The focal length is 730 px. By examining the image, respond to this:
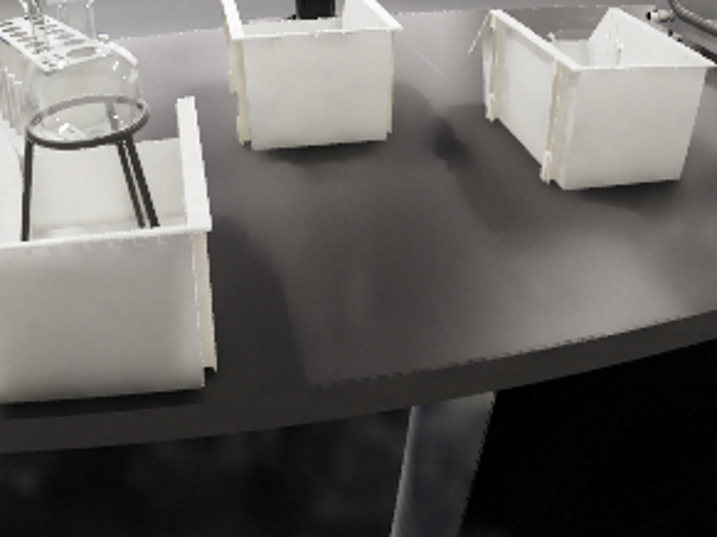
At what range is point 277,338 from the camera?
0.445m

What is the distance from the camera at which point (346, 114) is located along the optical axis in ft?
2.160

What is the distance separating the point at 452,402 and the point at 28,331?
1.834 feet

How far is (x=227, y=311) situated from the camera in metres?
0.464

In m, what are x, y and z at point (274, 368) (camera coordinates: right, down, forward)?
(-0.048, 0.059, 0.423)

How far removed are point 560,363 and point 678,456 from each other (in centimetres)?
56.0

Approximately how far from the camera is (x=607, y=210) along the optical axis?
58.3cm

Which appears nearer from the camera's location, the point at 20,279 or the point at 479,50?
the point at 20,279

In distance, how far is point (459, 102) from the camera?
767mm

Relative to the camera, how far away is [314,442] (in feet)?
3.201

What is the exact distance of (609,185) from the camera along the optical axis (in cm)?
61.8

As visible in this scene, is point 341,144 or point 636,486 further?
point 636,486

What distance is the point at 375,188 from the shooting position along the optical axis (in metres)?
0.605

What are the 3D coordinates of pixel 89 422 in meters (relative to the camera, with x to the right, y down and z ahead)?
(-0.148, 0.090, 0.385)

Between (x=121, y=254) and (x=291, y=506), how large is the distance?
798 millimetres

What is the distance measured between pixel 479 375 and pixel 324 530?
30.02 inches

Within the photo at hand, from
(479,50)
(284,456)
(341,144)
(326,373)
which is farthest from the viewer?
(284,456)
